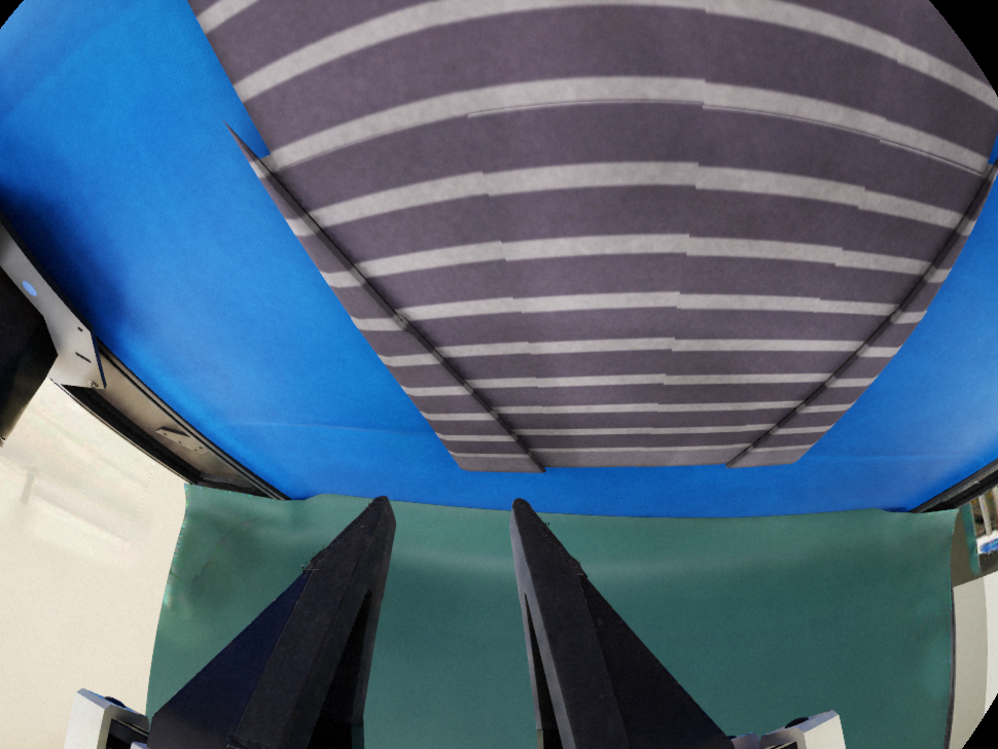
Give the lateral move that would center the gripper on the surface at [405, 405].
left: 34 millimeters

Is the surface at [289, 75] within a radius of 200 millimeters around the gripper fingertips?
yes

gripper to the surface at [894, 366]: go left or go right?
right

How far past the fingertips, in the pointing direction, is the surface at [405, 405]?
112 millimeters

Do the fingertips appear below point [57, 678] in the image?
no

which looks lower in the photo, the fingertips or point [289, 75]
the fingertips

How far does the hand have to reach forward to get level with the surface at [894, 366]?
56 millimeters

